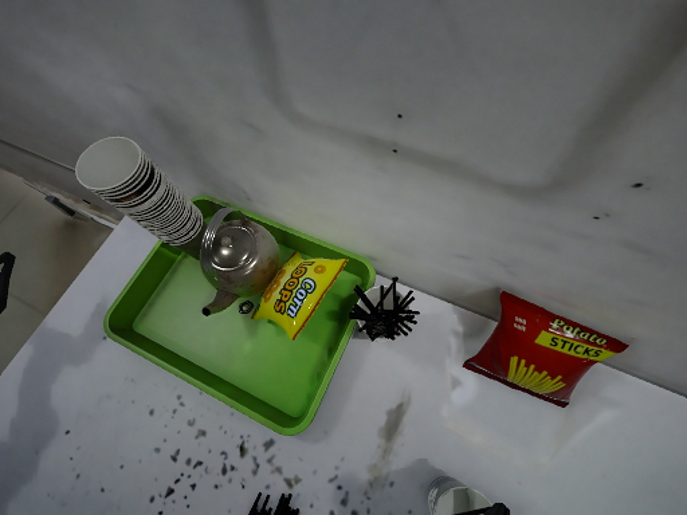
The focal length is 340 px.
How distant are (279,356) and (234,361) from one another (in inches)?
2.82

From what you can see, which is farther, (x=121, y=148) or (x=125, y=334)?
(x=125, y=334)

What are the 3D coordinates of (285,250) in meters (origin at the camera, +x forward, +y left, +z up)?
(0.591, 0.102, 0.013)

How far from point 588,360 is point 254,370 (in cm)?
44.5

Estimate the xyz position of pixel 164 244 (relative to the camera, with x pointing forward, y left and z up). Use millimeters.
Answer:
(573, 305, 22)

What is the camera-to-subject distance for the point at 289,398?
494mm

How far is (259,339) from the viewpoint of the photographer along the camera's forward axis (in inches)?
20.94

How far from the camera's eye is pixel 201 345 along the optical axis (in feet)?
1.757

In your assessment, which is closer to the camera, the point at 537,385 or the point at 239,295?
the point at 537,385

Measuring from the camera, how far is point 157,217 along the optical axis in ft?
1.434

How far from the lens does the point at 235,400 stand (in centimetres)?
46.3

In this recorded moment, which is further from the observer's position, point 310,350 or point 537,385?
point 310,350

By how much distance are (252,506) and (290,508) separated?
0.165 ft

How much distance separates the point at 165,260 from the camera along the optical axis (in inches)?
22.93

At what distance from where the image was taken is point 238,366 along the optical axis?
1.699 ft

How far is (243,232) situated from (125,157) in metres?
0.172

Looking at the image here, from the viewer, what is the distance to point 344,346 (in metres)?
0.477
